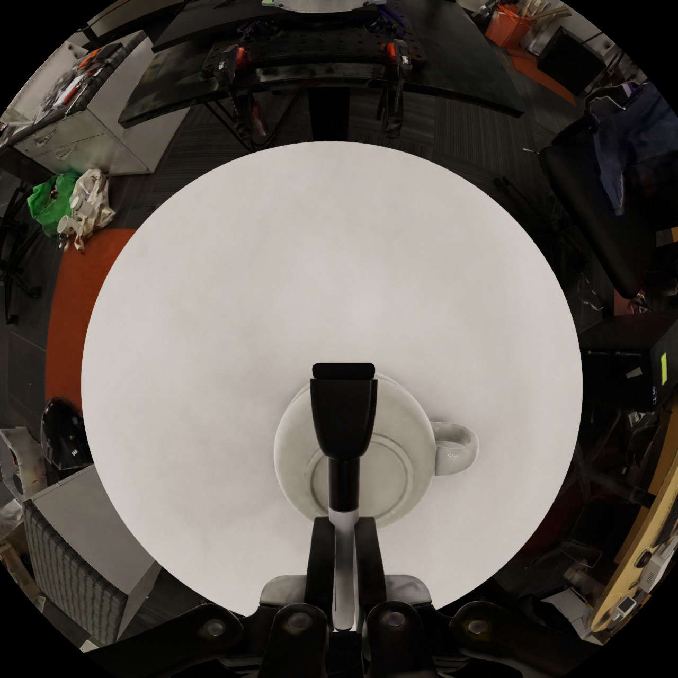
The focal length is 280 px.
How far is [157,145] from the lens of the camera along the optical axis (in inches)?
35.02

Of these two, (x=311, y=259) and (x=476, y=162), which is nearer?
(x=311, y=259)

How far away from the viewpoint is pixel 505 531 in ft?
0.768

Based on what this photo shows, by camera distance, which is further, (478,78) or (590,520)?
(590,520)

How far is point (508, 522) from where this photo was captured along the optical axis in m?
0.234

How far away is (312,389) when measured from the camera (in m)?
0.078

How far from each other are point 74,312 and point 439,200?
1577mm

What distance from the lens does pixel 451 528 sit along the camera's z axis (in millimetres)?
234

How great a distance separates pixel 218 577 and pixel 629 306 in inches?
82.25

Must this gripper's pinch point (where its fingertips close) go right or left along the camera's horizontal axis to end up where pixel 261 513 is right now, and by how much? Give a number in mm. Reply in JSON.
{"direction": "left", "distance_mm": 78}

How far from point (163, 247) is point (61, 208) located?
56.98 inches

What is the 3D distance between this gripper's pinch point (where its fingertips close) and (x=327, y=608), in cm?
3.8

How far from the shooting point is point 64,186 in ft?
2.545

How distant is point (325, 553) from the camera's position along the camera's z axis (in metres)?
0.064

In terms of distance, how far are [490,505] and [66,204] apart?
1855 mm

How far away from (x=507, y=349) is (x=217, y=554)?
0.383 m

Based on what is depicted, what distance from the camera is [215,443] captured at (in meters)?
0.233

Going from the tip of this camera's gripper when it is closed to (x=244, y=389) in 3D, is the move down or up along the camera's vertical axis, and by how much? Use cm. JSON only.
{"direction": "up", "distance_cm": 2.6}

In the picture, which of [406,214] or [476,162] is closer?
[406,214]

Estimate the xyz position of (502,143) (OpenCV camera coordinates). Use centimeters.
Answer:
(83.2, -99.4, 99.7)

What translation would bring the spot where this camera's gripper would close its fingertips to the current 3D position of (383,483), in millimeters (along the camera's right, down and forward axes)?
(24, 13, 62)

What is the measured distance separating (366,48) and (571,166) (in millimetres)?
725

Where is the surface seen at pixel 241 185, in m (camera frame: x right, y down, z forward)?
(-0.096, -0.152, 0.236)

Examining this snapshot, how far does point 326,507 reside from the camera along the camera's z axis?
14.5 centimetres

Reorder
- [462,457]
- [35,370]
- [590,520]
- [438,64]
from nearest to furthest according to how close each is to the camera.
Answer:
[462,457]
[438,64]
[590,520]
[35,370]

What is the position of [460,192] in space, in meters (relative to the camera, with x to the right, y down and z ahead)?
(0.123, -0.149, 0.238)

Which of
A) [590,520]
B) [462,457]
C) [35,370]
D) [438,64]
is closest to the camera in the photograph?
[462,457]
